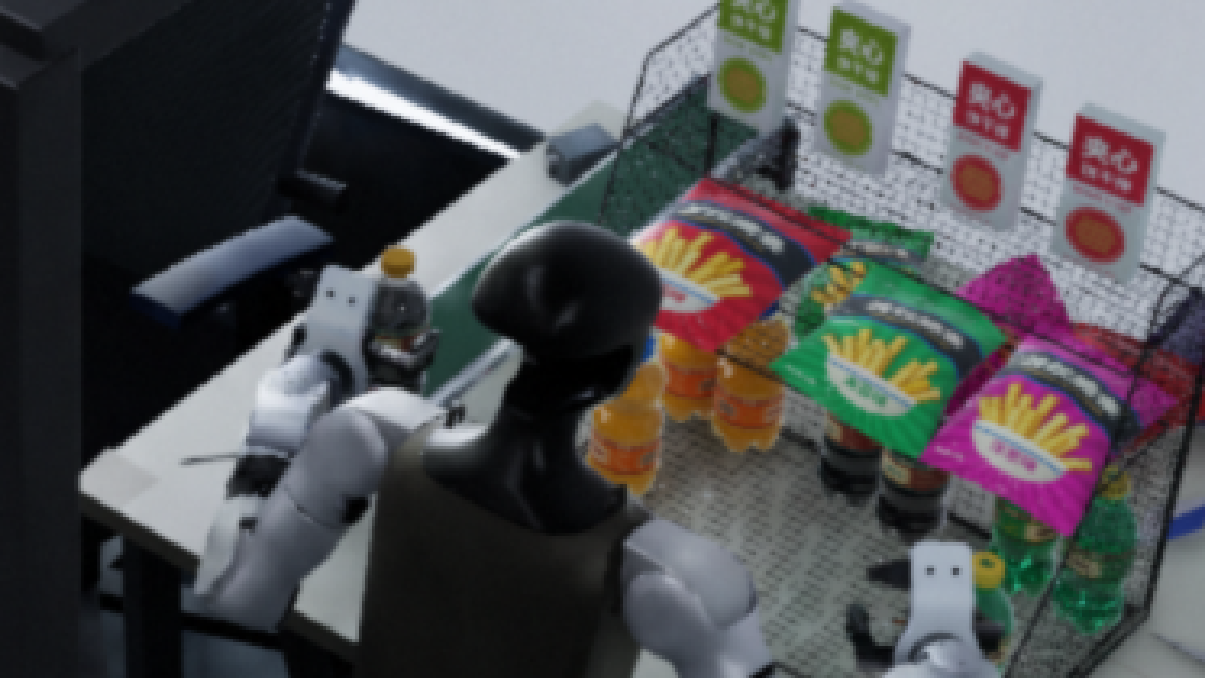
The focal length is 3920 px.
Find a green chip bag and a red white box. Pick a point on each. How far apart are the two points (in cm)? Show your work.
Green chip bag: at (906, 359), depth ≈ 320.4 cm
Red white box: at (1103, 227), depth ≈ 312.8 cm
Difference across the image ≈ 18.3 cm
Depth difference = 320.4 − 312.8 = 7.6 cm
Total distance = √(difference across the image² + depth difference²) = √(18.3² + 7.6²) = 19.8 cm
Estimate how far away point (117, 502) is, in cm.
339.8
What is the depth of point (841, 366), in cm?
320.5
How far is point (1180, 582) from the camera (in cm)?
337.7
